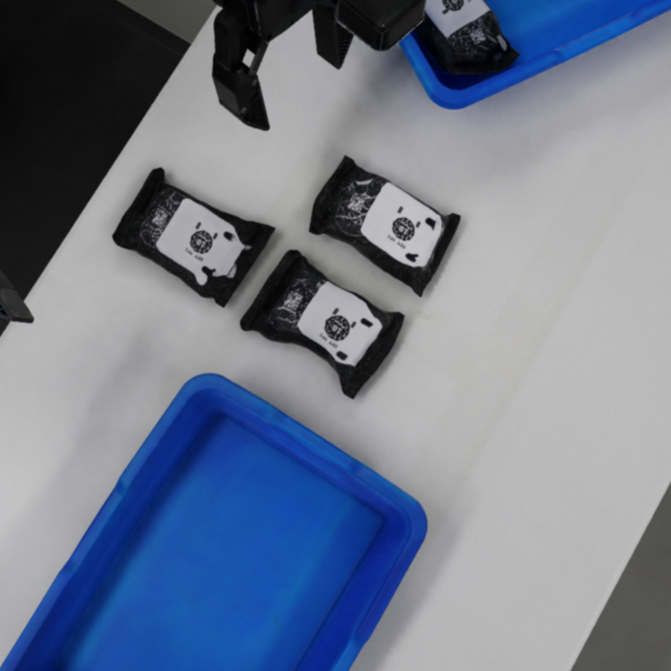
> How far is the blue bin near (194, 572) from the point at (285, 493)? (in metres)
0.106
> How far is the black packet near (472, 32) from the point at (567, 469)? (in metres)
0.414
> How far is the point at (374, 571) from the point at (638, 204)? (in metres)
0.423
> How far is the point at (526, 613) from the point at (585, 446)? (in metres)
0.159
